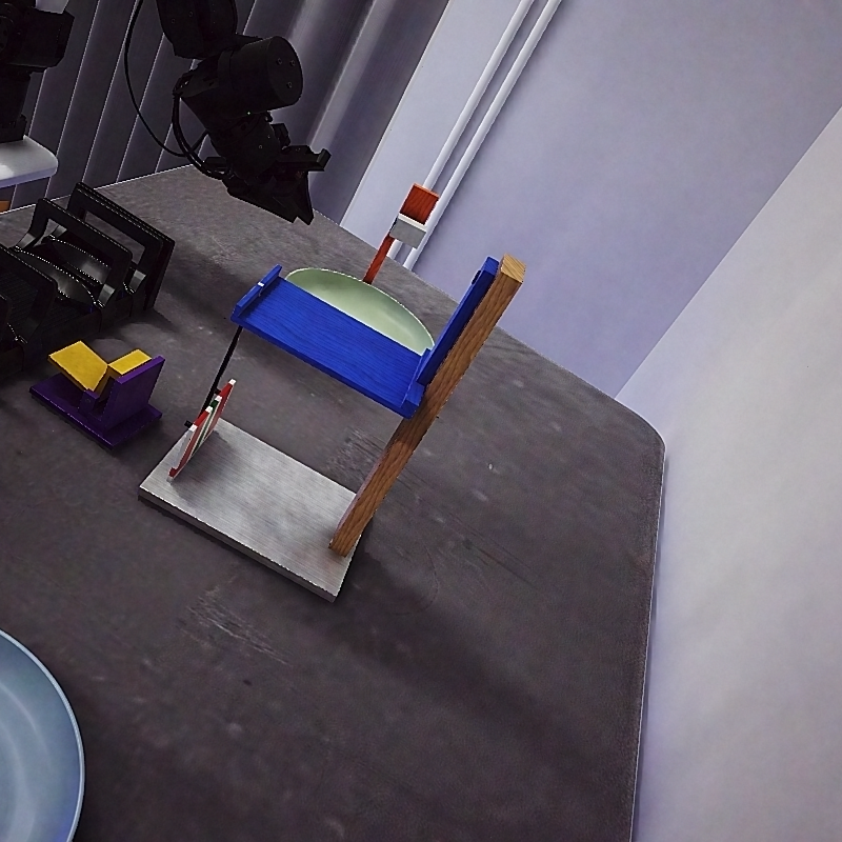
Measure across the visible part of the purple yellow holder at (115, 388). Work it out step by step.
Real size ≈ 9.8 cm
Edge pixels: (60, 349), (158, 419)
Size in pixels = √((158 − 60)² + (419 − 349)²) = 120 px
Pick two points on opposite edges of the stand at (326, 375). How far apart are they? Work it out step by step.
Real size ≈ 16.0 cm
Edge pixels: (230, 319), (425, 434)
Size in pixels = √((425 − 230)² + (434 − 319)²) = 226 px
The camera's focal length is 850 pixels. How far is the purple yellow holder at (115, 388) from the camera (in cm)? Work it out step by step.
Depth = focal length × real size ÷ size in pixels = 850 × 9.8 ÷ 120 = 69.4 cm
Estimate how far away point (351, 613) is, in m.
0.65
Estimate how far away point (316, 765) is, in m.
0.53
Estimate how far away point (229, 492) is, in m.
0.68
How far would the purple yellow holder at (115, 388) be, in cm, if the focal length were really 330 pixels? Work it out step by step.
Depth = focal length × real size ÷ size in pixels = 330 × 9.8 ÷ 120 = 27.0 cm
